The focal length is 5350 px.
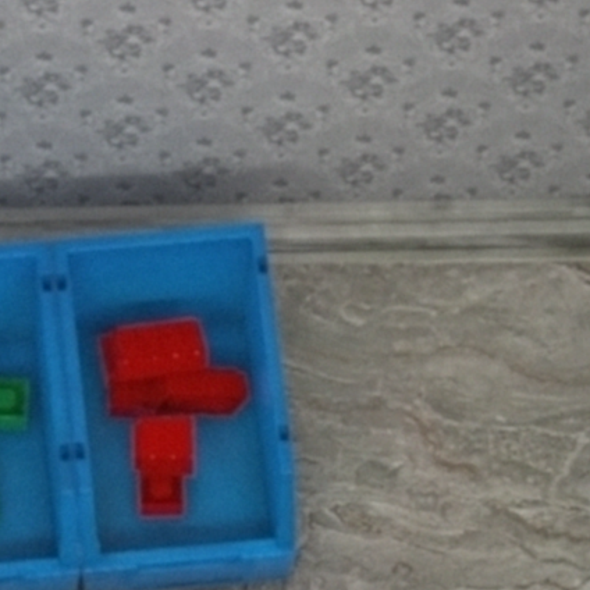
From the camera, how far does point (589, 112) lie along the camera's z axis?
3.83 m

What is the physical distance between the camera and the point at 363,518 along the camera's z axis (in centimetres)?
381.1

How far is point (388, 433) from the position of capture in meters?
3.84

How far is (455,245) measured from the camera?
155.17 inches

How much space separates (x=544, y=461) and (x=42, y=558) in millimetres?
368

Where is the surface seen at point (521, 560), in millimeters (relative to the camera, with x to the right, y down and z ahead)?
(161, 188, 3800)

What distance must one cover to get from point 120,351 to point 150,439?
0.07m

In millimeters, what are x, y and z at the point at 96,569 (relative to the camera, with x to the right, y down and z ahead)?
(-138, 191, 3726)

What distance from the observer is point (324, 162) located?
3883 millimetres

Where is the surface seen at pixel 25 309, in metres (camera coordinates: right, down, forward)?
(-0.193, 0.010, 3.832)

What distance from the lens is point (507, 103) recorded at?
3.82 metres

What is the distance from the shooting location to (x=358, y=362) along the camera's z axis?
386.8 centimetres

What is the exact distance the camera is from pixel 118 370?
3.78 m

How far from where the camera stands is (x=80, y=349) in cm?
385.9

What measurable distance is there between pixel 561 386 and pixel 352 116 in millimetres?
249
